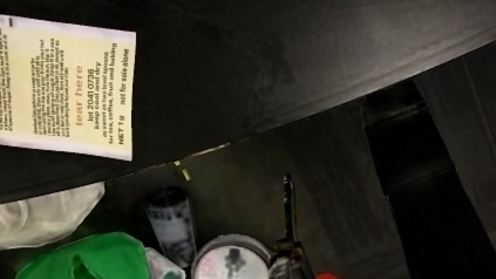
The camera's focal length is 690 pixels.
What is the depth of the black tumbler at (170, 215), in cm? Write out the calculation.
Actual span ≈ 16.6 cm
Endpoints: (161, 187), (187, 265)
Span in pixels = sqrt((187 - 161)^2 + (265 - 187)^2) = 82 px
Distance = focal length * actual span / span in pixels = 690 * 16.6 / 82 = 139.7 cm
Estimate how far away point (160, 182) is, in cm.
139.2
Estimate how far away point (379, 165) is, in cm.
73.6
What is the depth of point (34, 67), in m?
0.281
